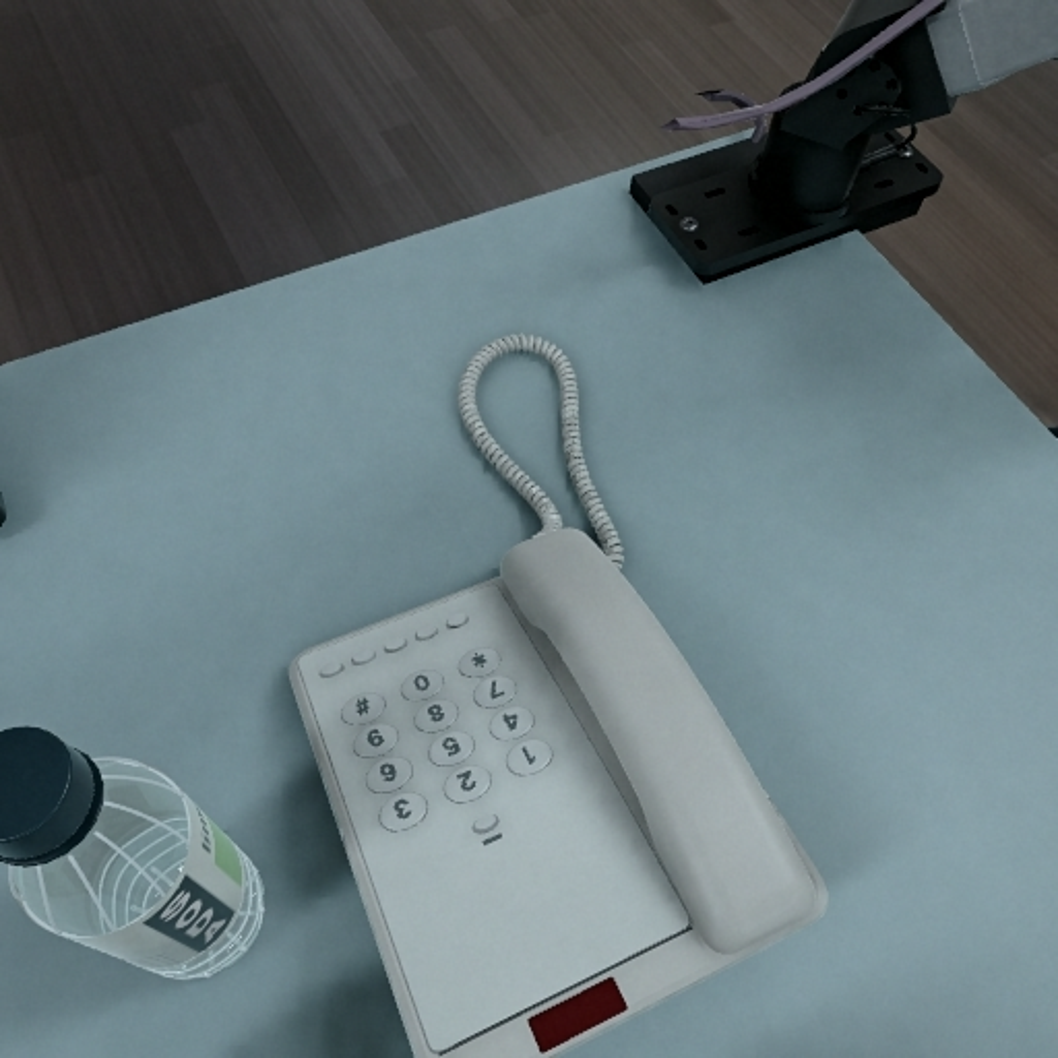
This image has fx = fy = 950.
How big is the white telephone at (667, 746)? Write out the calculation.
Actual span ≈ 20.0 cm
Opposite edges: (549, 533), (772, 935)
Span in pixels = √((772 − 549)² + (935 − 533)²) = 460 px
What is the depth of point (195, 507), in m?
0.52
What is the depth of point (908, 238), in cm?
172.2
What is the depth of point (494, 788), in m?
0.39
